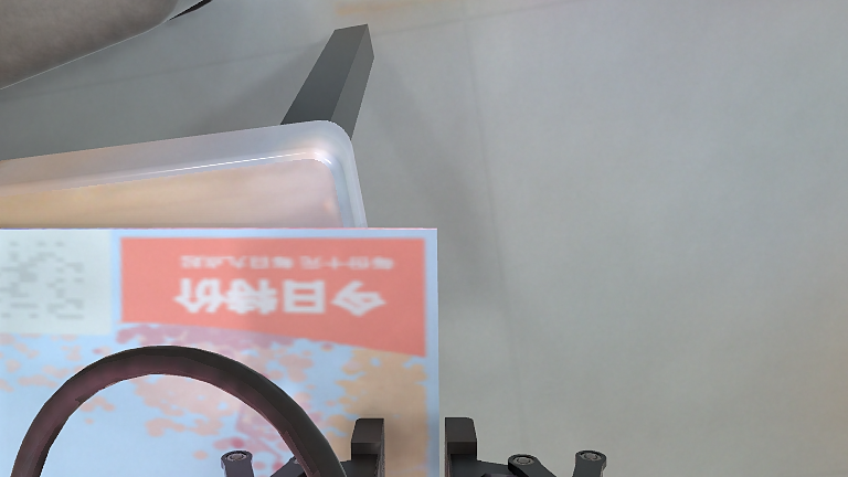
Q: How far is the spot at (412,453) in front of your fingers, counting only the direction they point?
A: 0.2 inches.
Q: gap between jaw tips and the spot at (346,455)?
A: 0.8 inches.
Q: move needed by the fingertips to reach the spot at (99,459), gripper frame
[a] left: 3.5 inches, then down: 0.2 inches, then forward: 0.2 inches
[b] right: 3.5 inches, then down: 0.2 inches, then forward: 0.2 inches
A: [a]
